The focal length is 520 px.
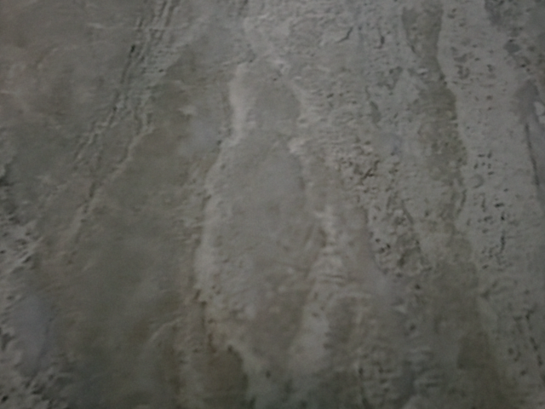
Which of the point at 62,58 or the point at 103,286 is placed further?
the point at 62,58

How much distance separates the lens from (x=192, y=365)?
128 mm

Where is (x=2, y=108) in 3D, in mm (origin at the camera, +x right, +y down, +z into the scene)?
(-78, -27, 151)

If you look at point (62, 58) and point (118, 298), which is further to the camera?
point (62, 58)

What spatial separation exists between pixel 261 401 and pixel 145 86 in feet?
0.30

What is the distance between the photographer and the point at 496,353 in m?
0.13

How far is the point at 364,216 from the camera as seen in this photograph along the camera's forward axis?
0.460ft

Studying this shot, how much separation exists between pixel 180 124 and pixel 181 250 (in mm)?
37

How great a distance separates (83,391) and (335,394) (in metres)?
0.06

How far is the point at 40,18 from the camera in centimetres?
16.2

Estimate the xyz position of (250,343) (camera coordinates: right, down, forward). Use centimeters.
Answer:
(-0.5, 3.4, 12.9)

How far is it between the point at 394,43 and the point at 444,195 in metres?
0.05

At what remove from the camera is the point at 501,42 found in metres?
0.16

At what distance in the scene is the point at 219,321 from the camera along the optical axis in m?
0.13

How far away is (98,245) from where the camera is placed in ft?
0.45

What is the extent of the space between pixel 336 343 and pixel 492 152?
0.227ft

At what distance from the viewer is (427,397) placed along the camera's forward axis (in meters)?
0.12

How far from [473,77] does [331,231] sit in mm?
65

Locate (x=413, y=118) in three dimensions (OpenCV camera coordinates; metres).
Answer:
(0.041, -0.025, 0.150)

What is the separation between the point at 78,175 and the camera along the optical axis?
5.68 inches
